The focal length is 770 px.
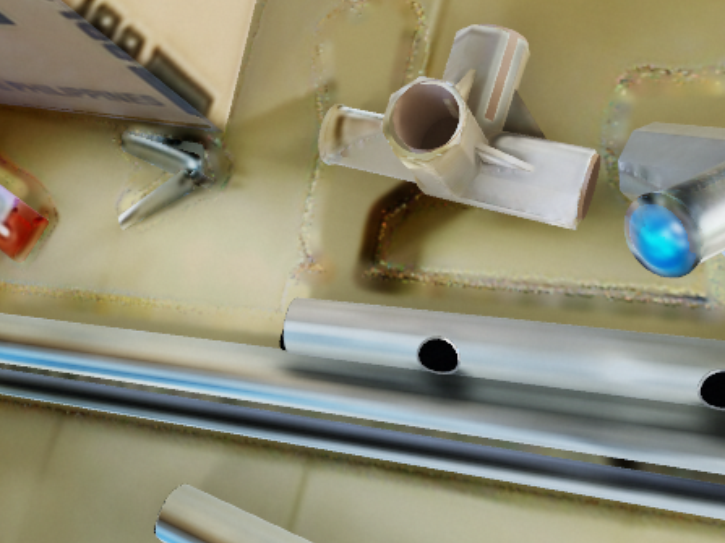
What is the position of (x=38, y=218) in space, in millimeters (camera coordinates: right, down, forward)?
(-139, -23, 328)

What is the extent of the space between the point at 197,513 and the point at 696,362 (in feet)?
0.557

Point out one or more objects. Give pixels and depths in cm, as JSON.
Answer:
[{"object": "thick long silver pole", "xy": [276, 375], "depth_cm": 26.7}, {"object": "silver nail clipper", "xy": [161, 148], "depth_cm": 31.7}, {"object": "thin long silver pole", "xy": [354, 436], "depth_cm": 26.7}, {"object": "pipe connector", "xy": [501, 154], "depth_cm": 24.3}]

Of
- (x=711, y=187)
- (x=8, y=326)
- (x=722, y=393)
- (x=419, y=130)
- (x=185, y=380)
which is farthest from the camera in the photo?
(x=8, y=326)

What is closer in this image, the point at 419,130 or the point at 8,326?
the point at 419,130

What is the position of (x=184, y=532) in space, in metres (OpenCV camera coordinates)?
(-0.062, 0.090, 0.266)

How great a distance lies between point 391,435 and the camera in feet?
0.868

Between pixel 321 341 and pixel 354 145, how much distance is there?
0.070 m

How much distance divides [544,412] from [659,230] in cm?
7.3

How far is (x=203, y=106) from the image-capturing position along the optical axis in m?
0.294

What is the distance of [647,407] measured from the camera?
0.233 m

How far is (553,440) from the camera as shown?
0.240 metres

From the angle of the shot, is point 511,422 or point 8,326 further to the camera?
point 8,326

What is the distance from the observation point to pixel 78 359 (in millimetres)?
293

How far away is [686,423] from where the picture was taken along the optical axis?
0.747 feet

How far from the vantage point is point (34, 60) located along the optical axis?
277 millimetres

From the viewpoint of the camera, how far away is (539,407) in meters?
0.240

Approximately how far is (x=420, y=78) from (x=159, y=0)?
95mm
